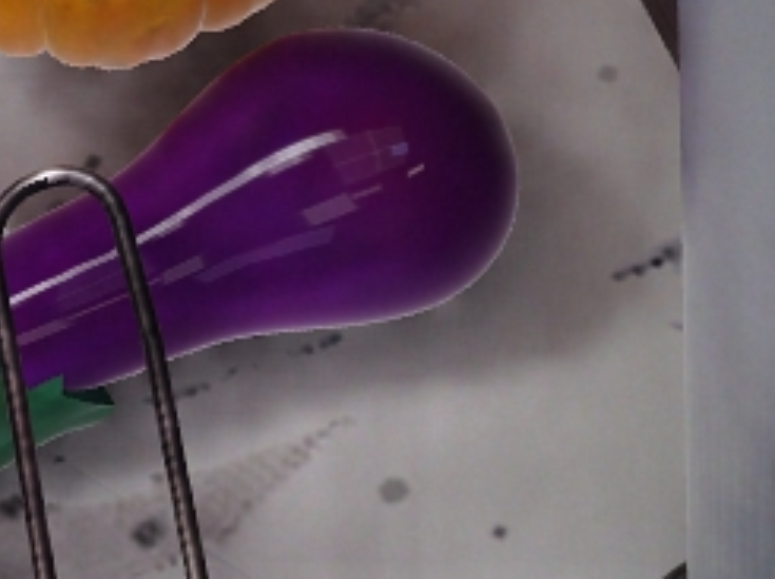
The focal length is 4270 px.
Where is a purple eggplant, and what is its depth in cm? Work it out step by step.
Location: (400, 162)
Edges: (271, 41), (363, 323)
Span in pixels = √((363 - 271)² + (323 - 41)²) = 297 px
True span ≈ 3.3 cm
Depth = focal length · true span / span in pixels = 4270 · 3.3 / 297 = 47.4 cm
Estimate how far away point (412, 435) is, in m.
0.483
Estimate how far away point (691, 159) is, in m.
0.361
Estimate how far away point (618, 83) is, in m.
0.506
